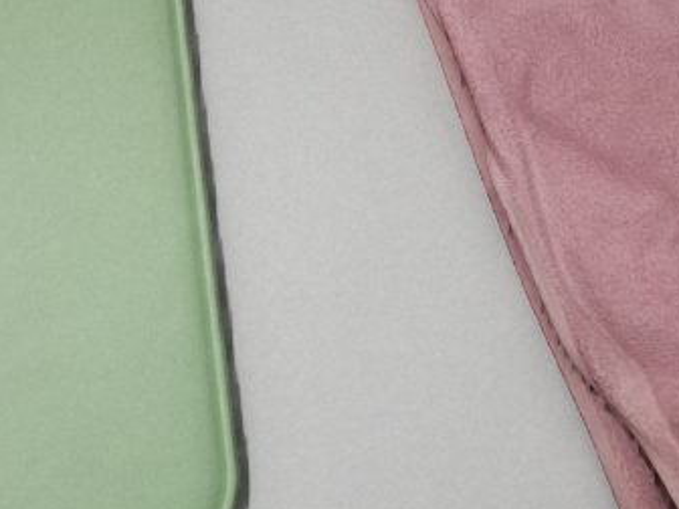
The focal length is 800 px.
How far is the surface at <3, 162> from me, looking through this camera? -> Roughly 11.5 in.
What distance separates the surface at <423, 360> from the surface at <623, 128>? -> About 5.0 in apart.
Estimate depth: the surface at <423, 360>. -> It's roughly 12.4 in from the lens.
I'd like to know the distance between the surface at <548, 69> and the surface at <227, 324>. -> Around 6.6 in.
